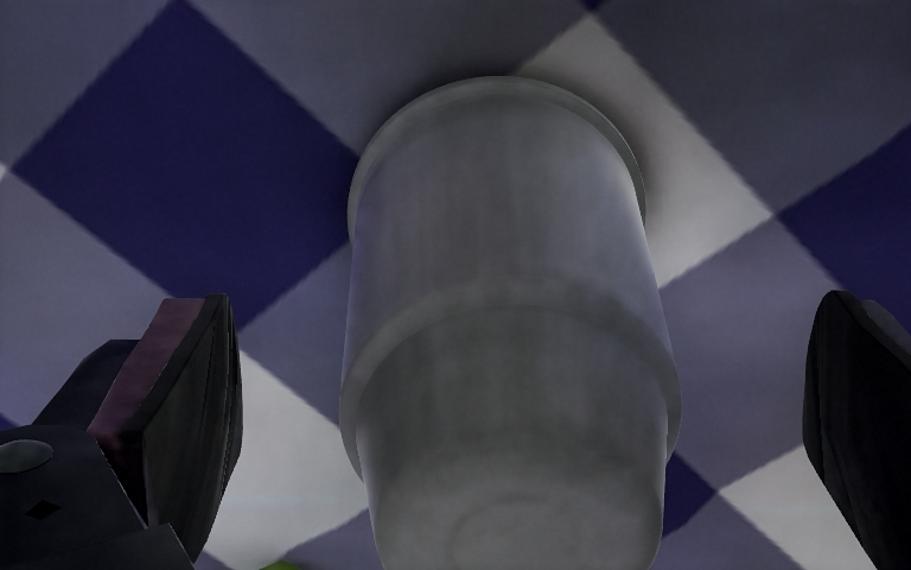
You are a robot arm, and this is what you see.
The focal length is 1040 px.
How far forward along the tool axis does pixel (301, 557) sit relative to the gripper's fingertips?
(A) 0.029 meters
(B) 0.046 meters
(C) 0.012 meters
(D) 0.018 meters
(B)
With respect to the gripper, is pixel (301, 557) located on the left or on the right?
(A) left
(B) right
(A)
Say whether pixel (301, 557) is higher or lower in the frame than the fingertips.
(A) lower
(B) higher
(A)
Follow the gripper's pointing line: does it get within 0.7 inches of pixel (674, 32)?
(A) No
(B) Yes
(A)
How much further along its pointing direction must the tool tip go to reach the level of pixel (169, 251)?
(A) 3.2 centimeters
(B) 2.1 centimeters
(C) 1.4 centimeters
(A)
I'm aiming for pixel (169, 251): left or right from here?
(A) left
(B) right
(A)
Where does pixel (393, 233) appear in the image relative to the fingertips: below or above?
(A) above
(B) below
(A)
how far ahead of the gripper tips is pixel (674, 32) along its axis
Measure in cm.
2.5 centimeters
